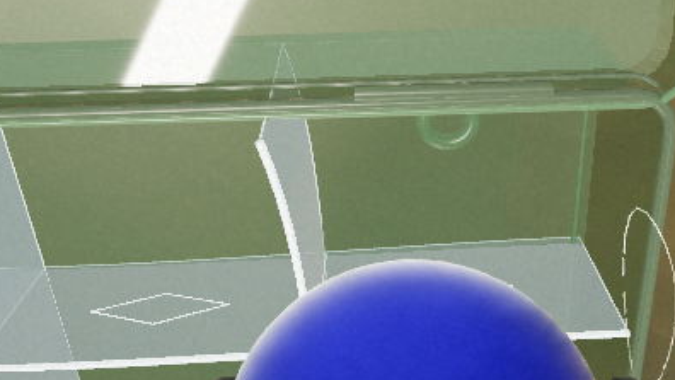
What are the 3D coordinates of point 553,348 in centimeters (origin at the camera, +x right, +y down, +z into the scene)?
(2.5, 1.8, 10.4)

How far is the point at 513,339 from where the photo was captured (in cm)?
10.1

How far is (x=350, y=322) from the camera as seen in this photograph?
0.337 ft

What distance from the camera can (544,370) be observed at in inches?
3.96

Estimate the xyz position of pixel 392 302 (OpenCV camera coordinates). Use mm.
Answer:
(6, 13, 104)

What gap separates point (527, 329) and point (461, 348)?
0.40 inches

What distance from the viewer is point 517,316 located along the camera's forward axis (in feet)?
0.345

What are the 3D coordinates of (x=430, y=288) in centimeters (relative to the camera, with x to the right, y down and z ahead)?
(1.1, 1.2, 10.6)

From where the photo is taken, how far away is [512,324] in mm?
103

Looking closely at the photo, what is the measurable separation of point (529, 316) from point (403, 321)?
0.017 m

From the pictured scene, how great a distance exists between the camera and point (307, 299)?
0.112 metres

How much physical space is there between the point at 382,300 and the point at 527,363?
0.018 metres

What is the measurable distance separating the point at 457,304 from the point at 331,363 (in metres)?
0.016

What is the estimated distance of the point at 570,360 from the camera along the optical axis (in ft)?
0.346

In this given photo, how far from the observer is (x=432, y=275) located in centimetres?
10.9

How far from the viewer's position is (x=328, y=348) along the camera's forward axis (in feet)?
0.332
